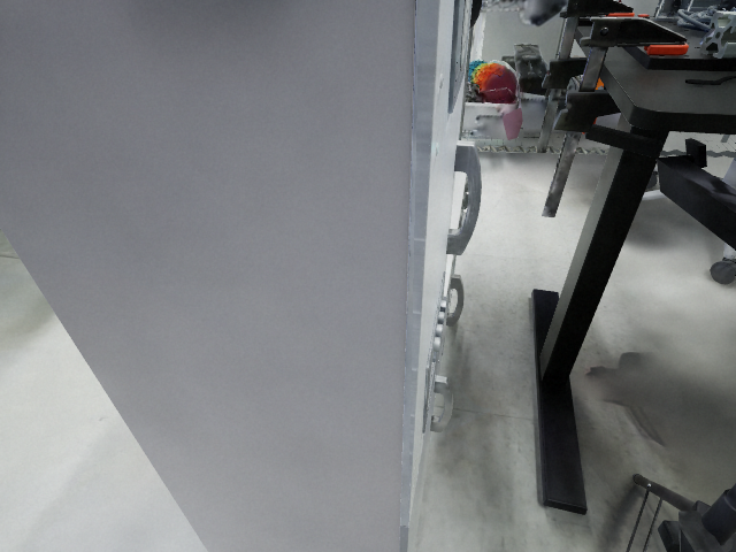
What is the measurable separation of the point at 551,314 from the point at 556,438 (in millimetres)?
374

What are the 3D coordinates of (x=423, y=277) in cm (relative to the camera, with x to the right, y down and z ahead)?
(3.1, 0.1, 23.5)

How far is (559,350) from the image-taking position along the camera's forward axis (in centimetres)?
89.0

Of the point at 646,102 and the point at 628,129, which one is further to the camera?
the point at 628,129

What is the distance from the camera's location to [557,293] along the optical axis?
119.6 centimetres

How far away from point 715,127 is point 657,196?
1.285 m

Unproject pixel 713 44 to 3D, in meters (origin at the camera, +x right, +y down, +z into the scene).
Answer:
(0.368, -0.247, 0.458)

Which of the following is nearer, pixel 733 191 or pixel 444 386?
pixel 733 191

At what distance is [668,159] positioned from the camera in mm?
400

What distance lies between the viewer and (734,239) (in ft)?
1.067

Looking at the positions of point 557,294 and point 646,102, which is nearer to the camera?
point 646,102

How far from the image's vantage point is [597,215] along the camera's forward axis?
2.359 ft

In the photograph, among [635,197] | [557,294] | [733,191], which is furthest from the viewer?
[557,294]

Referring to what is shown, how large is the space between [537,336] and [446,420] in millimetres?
516

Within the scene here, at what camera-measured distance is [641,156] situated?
2.075 ft

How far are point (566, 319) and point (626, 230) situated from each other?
0.211 m

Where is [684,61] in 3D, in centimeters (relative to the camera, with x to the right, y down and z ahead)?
(33.9, -23.0, 46.0)

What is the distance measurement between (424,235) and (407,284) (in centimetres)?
3.5

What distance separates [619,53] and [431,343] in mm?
455

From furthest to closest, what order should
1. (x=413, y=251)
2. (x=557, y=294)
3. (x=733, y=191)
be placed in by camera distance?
1. (x=557, y=294)
2. (x=733, y=191)
3. (x=413, y=251)

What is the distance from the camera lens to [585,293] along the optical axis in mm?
794

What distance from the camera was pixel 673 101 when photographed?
37.9 cm

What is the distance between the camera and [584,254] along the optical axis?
761mm
